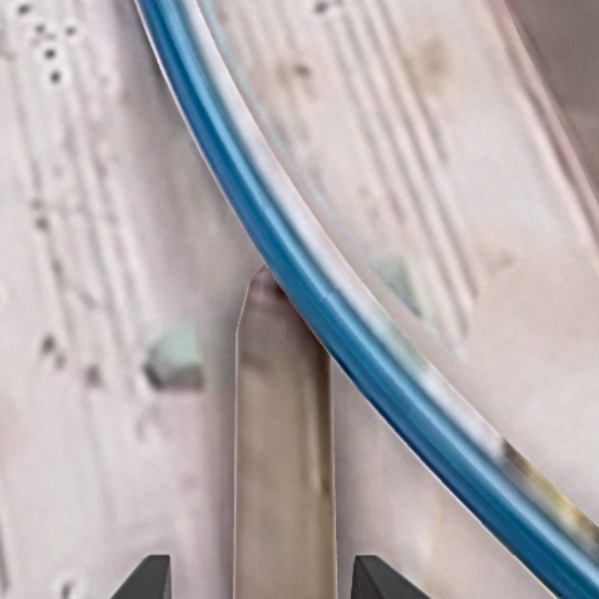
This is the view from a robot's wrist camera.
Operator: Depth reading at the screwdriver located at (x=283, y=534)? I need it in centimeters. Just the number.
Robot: 12.5
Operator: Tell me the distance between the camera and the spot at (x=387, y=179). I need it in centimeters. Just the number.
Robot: 16.7
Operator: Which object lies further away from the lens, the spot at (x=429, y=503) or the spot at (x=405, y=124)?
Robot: spot at (x=405, y=124)
